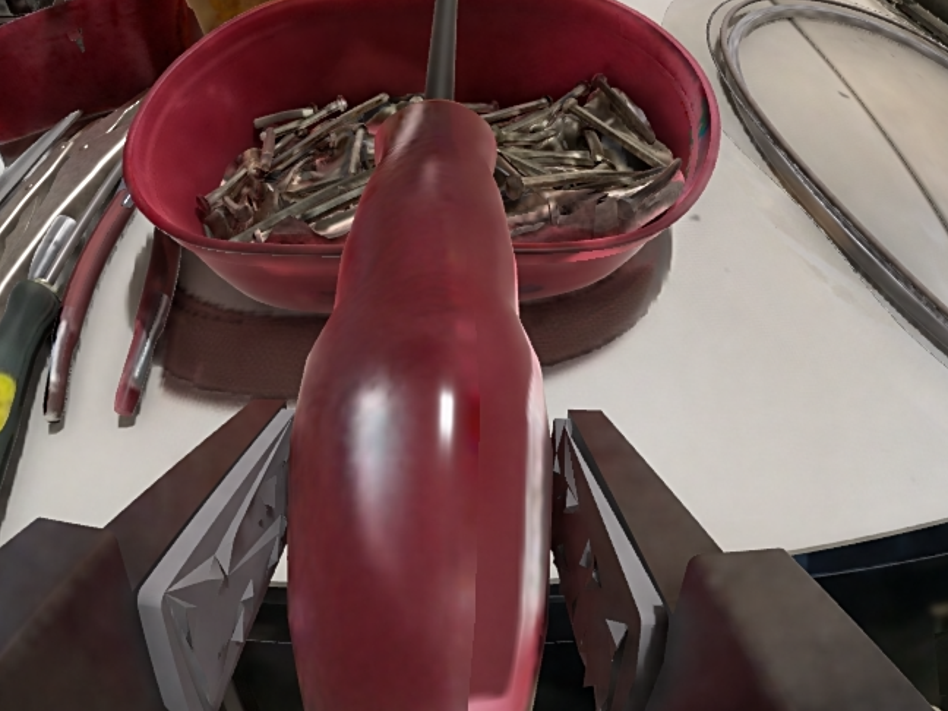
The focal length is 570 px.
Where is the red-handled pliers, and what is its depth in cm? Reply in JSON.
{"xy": [95, 262], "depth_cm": 19.8}
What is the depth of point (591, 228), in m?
0.161
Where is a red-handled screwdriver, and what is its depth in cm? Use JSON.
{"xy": [398, 347], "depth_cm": 5.7}
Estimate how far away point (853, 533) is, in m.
0.155
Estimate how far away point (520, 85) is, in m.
0.236
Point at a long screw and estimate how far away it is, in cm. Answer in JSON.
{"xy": [362, 108], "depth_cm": 22.4}
